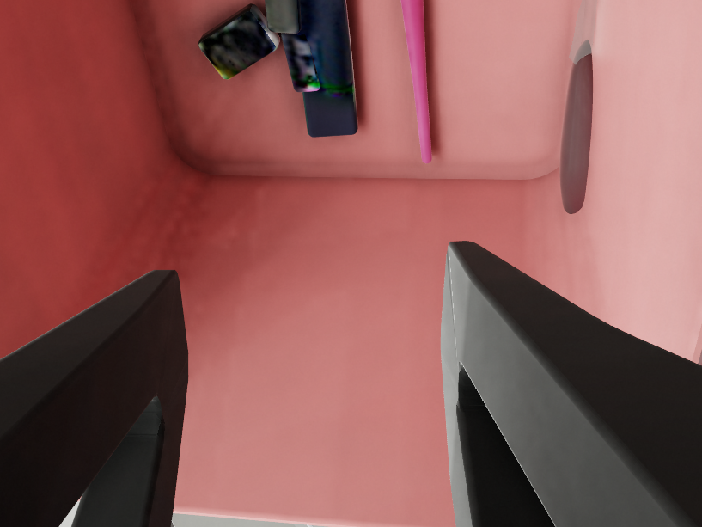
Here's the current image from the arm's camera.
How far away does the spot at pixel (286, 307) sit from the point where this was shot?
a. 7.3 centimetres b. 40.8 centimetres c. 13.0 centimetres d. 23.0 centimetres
d
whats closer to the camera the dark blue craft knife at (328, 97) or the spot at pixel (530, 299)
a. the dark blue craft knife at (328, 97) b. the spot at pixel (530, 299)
b
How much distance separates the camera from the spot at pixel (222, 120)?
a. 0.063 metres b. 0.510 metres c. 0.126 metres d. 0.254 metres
d
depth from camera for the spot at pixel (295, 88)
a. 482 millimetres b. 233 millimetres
b
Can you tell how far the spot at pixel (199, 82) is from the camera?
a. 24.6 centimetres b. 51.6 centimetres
a
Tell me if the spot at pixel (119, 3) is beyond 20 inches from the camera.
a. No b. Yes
a
